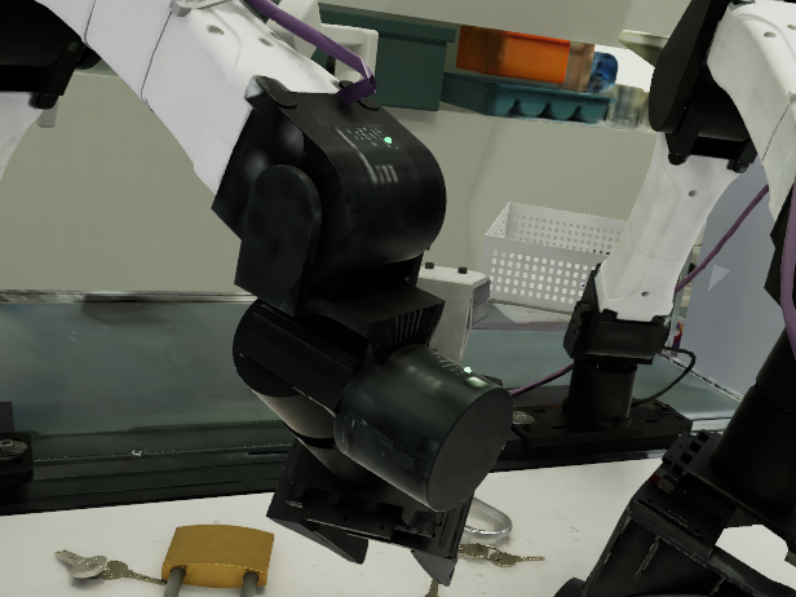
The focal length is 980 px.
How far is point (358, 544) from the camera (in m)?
0.58
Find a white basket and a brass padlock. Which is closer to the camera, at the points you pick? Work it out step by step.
White basket: at (540, 264), depth: about 141.5 cm
Brass padlock: at (238, 551), depth: about 66.0 cm
Depths: 66.0 < 141.5
Closer: brass padlock
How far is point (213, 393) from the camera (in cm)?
96.4
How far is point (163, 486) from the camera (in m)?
0.77
